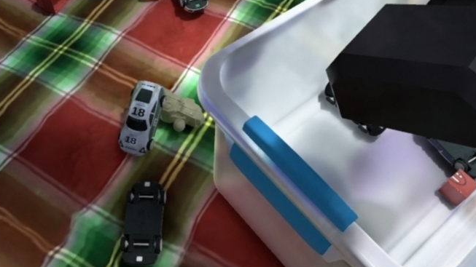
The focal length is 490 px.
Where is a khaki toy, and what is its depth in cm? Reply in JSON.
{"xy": [194, 116], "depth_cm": 39.6}
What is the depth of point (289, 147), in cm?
25.0
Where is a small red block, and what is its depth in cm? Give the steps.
Position in the image: (461, 190)
Opposite edges: (446, 199), (469, 176)
Size in pixels = sqrt((469 - 446)^2 + (199 - 176)^2) = 33 px
Real size ≈ 2.4 cm
Depth = focal length * real size / size in pixels = 490 * 2.4 / 33 = 35.6 cm
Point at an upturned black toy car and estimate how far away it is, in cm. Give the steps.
Position in the image: (144, 244)
Opposite edges: (139, 266), (146, 181)
Size in pixels = sqrt((146 - 139)^2 + (266 - 181)^2) = 85 px
Real size ≈ 6.0 cm
Depth = focal length * real size / size in pixels = 490 * 6.0 / 85 = 34.6 cm
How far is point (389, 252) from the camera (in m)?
0.357
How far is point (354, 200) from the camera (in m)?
0.378
